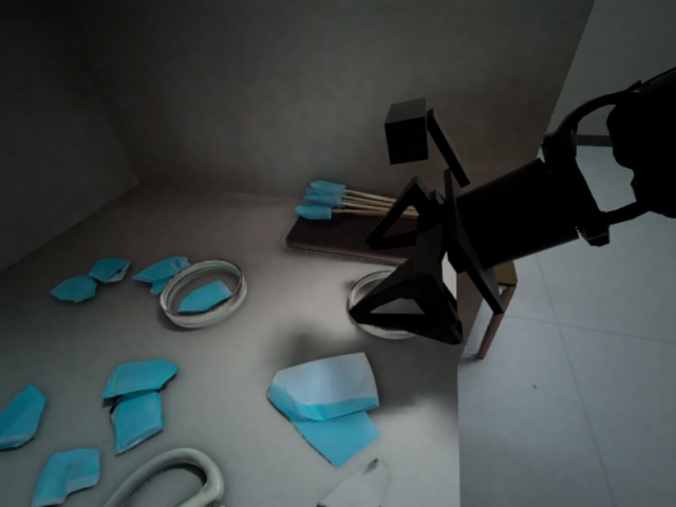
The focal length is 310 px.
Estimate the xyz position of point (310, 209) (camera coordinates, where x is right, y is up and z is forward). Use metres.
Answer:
(-0.038, 0.059, 0.412)

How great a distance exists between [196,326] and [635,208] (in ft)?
1.18

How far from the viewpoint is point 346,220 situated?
40.7 centimetres

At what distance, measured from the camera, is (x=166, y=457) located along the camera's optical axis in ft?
0.67

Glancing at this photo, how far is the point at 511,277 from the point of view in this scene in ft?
2.71

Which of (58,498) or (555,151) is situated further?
(58,498)

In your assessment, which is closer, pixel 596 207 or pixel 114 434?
pixel 596 207

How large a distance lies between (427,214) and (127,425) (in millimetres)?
268

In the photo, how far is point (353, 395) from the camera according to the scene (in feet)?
0.77

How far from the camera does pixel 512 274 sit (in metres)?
0.83

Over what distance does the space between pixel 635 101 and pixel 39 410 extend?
17.35 inches

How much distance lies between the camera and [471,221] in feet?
0.65

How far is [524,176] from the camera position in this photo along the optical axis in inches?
7.29

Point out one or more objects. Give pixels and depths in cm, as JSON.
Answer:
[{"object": "scissors", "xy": [207, 500], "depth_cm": 18.6}, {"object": "bent blue scrap", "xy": [76, 468], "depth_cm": 20.7}, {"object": "grey tape ring", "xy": [177, 287], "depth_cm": 33.8}, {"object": "flat blue scrap", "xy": [139, 425], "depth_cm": 22.5}]

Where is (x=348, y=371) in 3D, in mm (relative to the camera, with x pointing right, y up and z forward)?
(8, -96, 250)

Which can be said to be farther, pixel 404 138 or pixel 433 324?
pixel 433 324

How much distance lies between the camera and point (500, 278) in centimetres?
82.5

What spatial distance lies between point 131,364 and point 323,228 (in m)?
0.24
